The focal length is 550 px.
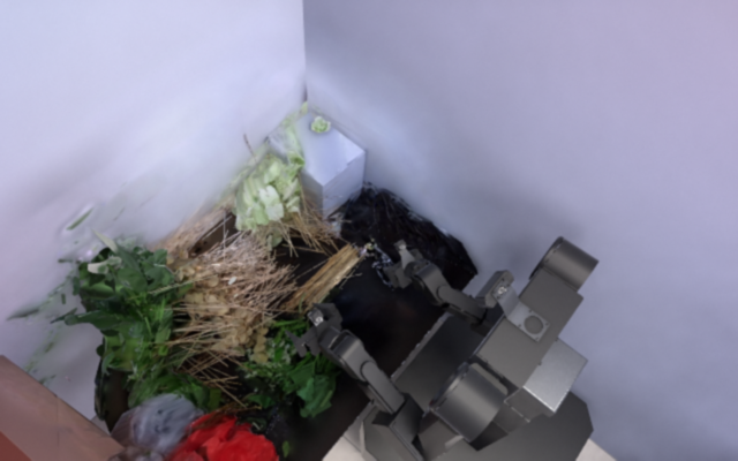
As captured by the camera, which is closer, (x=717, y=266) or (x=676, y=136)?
(x=676, y=136)

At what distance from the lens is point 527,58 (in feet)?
3.574

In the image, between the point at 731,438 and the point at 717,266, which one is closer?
the point at 717,266

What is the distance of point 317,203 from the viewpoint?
176.9 centimetres

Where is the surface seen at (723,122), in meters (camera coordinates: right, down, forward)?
(0.592, -0.180, 0.911)

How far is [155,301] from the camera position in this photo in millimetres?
1411

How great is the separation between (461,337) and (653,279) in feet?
2.640

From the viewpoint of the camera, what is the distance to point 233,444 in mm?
1418

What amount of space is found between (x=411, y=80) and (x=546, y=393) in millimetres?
806

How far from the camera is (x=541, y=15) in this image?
1005 mm

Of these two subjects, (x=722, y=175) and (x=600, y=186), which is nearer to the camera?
(x=722, y=175)

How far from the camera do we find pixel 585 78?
1.033 meters

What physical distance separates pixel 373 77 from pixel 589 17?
643mm

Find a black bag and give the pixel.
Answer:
[358,206]

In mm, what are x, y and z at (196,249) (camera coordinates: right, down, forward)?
(-553, 61, 1751)

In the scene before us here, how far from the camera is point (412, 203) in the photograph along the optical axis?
1.774 metres

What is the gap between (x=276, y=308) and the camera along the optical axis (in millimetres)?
1673

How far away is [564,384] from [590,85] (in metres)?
0.637
